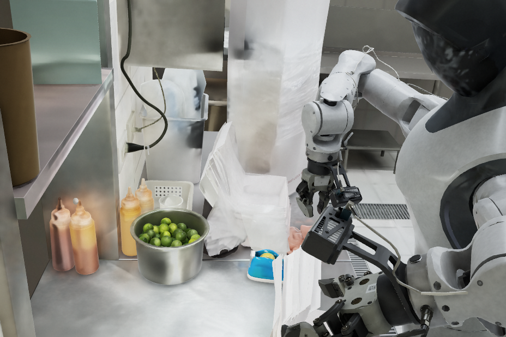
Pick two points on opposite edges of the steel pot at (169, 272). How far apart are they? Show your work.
Real span: about 15.4 cm
Edges: (135, 246), (203, 246)
Span in the image = 203 - 135 = 68 px
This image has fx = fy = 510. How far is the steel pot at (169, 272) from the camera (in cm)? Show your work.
Depth = focal length * real span / span in the image = 510 * 15.4 / 68 = 115.5 cm
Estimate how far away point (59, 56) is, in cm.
91.3
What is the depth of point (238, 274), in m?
1.260
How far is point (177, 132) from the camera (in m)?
1.568
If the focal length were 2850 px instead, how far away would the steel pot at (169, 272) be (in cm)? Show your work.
Depth = focal length * real span / span in the image = 2850 * 15.4 / 68 = 645.4 cm
